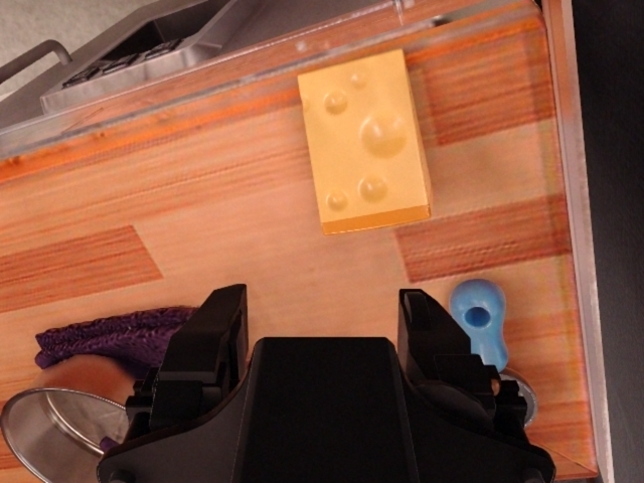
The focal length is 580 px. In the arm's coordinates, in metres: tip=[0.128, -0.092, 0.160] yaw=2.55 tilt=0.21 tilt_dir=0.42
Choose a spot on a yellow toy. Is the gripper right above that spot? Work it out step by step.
Yellow toy: at (373, 107)
Spot straight below the gripper: (339, 215)
Gap right in the image ≈ 0.013 m
Gap up in the image ≈ 0.053 m
Image right, in the arm's axes = (cos(yaw), sin(yaw)) = (cos(2.55), sin(2.55)) = (-0.830, 0.558)
Image up, in the arm's axes = (-sin(yaw), cos(yaw)) = (-0.558, -0.830)
Move = gap right × image right + gap up × image up = 0.013 × (-0.830, 0.558) + 0.053 × (-0.558, -0.830) = (-0.040, -0.037) m
Target = tip + move = (0.128, -0.092) + (-0.040, -0.037) = (0.088, -0.129) m
Length of the move = √((-0.040)² + (-0.037)²) = 0.054 m
Lined up (within 0.02 m)? 0.054 ≥ 0.02, so no
